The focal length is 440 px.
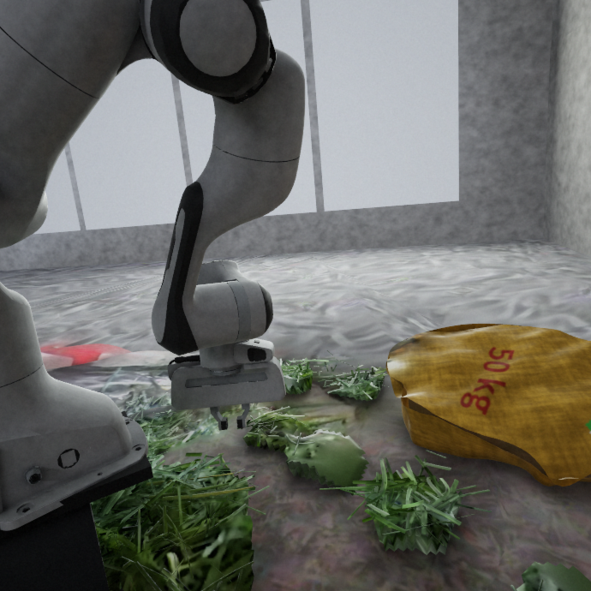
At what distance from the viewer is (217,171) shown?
519 millimetres

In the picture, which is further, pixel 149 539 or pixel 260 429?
pixel 260 429

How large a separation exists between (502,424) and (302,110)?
0.649 m

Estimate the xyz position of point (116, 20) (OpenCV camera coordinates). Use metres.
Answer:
(-0.161, -0.246, 0.382)

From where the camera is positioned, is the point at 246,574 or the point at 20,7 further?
the point at 246,574

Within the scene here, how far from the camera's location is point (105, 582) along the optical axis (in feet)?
1.783

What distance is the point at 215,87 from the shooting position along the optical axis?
0.398 meters

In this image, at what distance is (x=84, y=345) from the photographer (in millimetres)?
1590

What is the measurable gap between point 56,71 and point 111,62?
51 mm

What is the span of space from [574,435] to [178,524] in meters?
0.652

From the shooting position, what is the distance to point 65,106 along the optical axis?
40.2cm

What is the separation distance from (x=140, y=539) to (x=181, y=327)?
0.286 m

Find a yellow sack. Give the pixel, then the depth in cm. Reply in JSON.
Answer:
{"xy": [554, 393], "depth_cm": 82.7}

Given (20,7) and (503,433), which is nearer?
(20,7)

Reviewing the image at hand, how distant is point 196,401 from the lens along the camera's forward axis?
0.762 metres

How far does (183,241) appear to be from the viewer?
54.6cm

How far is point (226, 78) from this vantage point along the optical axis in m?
0.390

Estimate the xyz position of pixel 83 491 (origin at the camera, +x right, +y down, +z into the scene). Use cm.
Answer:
(-24.0, 22.1, 49.7)
